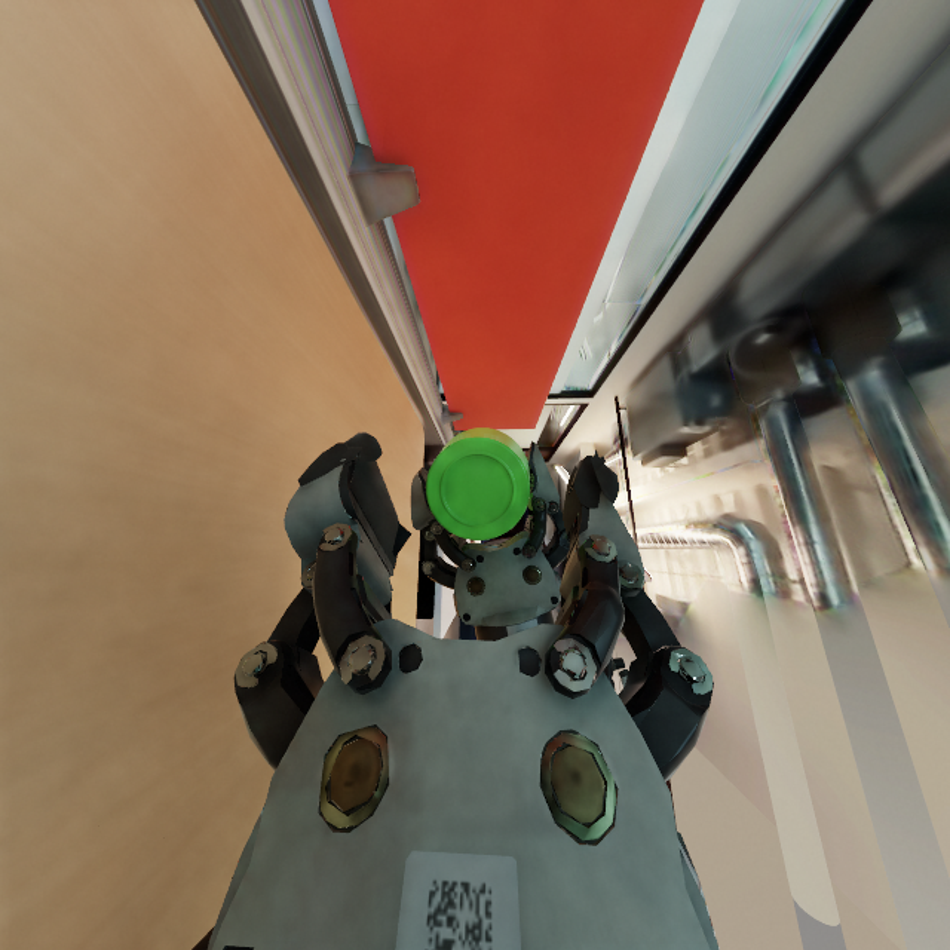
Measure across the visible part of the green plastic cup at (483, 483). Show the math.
True size ~ 5.2 cm
Opposite edges: (426, 483), (529, 483)
Apparent size = 529 - 426 = 103 px
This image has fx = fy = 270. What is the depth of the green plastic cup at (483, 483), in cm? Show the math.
Distance = focal length * true size / apparent size = 270 * 5.2 / 103 = 13.6 cm
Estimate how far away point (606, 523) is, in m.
0.094
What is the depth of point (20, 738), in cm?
11.6
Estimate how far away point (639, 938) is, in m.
0.037
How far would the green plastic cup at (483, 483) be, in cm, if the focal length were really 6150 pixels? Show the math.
Distance = focal length * true size / apparent size = 6150 * 5.2 / 103 = 310.5 cm
